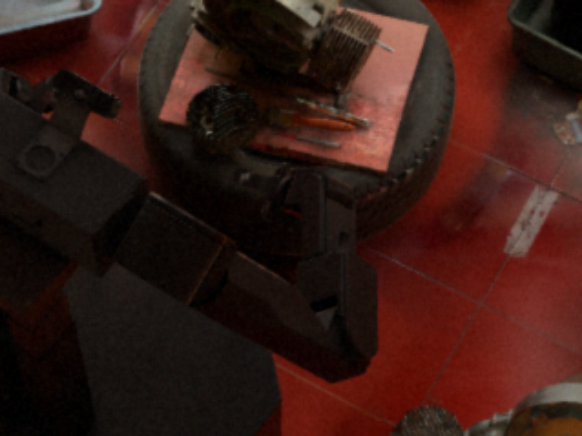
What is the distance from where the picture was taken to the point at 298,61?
9.440ft

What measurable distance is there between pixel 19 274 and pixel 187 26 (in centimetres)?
102.6

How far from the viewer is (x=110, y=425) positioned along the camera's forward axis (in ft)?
8.523

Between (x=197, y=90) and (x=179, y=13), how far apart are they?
0.628 feet

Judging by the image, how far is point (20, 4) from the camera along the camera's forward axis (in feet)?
10.906

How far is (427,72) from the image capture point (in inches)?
118.38

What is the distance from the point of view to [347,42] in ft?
9.214

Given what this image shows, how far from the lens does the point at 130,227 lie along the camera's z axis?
208.6 cm

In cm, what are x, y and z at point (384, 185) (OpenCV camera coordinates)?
(16.9, -6.0, 289.4)

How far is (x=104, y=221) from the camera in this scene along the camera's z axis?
2.058m

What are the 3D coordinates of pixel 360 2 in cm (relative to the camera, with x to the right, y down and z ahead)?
(13.6, -42.2, 311.2)

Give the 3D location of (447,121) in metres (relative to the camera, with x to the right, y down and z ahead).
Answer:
(0.293, -0.181, 2.979)

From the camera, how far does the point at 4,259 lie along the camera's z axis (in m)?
2.160

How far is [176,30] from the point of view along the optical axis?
10.000 ft
